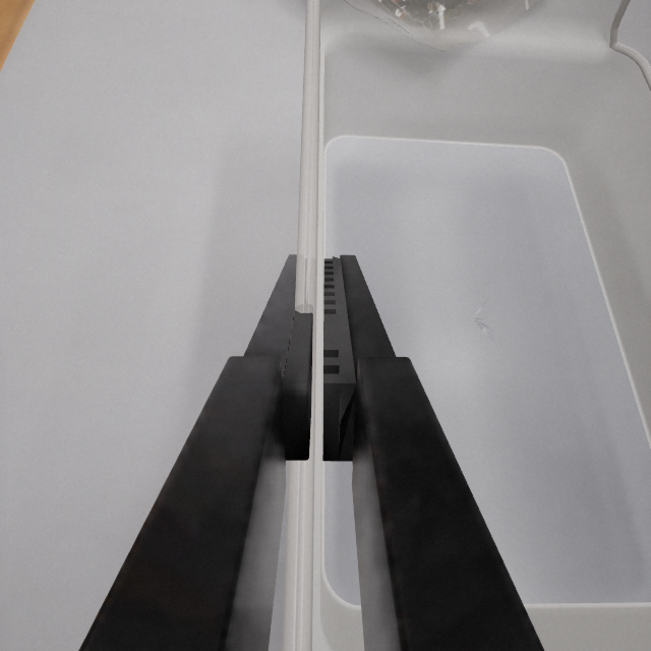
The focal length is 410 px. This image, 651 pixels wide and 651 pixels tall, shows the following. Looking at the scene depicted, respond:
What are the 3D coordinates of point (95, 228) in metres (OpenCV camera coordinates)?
(-0.111, -0.047, 0.195)

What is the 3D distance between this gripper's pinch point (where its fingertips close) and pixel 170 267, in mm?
117

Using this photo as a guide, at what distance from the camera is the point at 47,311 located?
177mm

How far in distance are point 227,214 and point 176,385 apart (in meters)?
0.089

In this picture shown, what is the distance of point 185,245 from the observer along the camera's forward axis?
19.5cm

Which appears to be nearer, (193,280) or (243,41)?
(193,280)

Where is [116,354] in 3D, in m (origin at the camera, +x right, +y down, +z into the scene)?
(-0.088, 0.012, 0.171)

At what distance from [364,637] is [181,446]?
137 millimetres

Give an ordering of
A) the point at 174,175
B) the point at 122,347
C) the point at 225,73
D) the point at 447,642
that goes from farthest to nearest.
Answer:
the point at 225,73
the point at 174,175
the point at 122,347
the point at 447,642

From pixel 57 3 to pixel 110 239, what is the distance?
0.192 metres

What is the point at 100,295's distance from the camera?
0.181 meters

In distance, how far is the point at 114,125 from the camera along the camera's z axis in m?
0.222

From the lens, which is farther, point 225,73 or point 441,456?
point 225,73

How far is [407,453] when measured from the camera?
3.2cm

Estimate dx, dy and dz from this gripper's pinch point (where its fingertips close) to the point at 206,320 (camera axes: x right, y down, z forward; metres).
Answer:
(-0.052, 0.009, 0.082)

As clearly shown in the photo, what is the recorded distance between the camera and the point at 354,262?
0.091 metres

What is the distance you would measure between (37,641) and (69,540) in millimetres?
29

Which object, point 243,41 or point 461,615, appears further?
point 243,41

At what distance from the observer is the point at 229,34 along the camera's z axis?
0.260m

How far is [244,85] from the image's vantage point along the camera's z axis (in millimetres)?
242

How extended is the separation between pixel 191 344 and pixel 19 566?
0.312ft

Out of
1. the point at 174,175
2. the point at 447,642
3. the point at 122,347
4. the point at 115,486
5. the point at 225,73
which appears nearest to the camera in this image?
the point at 447,642

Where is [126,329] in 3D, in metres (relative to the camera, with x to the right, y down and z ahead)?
(-0.086, 0.002, 0.176)

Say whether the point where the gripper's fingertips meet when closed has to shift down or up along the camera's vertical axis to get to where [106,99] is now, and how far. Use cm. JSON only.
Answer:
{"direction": "up", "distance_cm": 11.7}

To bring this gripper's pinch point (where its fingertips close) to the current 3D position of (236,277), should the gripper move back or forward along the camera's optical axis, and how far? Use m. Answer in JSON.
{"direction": "forward", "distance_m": 0.091}

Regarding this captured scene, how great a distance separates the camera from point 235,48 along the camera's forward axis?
0.836 feet
